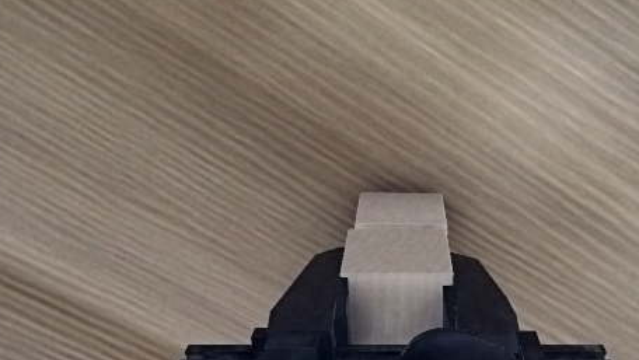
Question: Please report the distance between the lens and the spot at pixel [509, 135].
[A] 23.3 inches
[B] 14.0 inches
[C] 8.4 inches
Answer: C

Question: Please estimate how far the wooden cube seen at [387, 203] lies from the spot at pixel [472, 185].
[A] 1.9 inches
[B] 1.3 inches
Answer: B

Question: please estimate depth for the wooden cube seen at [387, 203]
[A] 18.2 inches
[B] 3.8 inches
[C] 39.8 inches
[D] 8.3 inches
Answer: D

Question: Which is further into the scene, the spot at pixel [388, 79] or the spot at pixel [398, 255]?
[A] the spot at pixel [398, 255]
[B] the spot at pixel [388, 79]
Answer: B

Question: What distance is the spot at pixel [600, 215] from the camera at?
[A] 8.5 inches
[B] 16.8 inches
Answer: A

